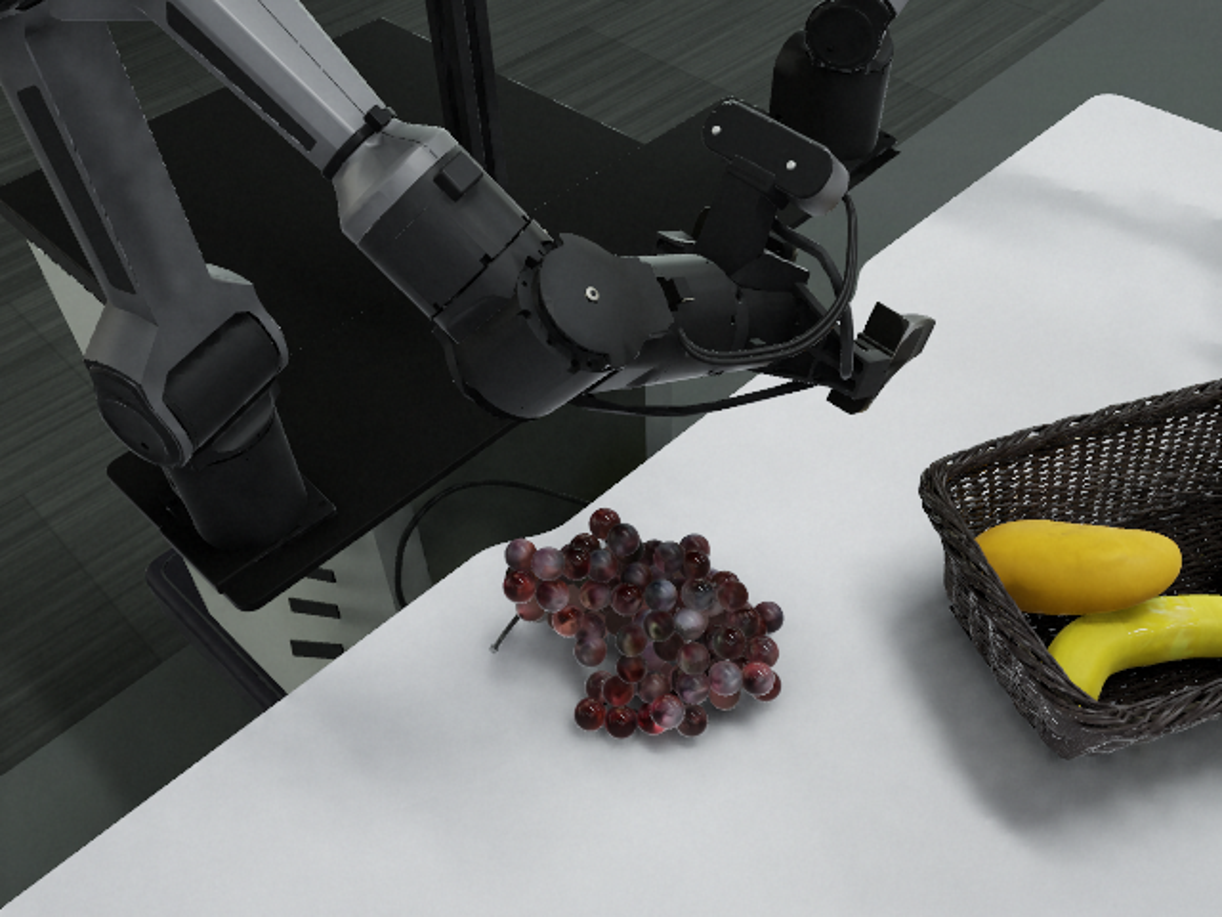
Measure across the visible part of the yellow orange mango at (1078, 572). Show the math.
Physical size ≈ 5.2 cm
Edge pixels: (1078, 523), (1078, 614)
Size in pixels = 614 − 523 = 91 px
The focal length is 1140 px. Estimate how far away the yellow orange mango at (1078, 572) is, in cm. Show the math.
Distance from the camera = focal length × physical size / size in pixels = 1140 × 5.2 / 91 = 65.1 cm
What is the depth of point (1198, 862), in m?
0.587
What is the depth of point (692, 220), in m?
0.962
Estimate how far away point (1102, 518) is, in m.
0.727
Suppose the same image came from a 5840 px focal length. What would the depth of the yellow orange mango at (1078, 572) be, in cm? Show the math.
Distance from the camera = focal length × physical size / size in pixels = 5840 × 5.2 / 91 = 333.7 cm
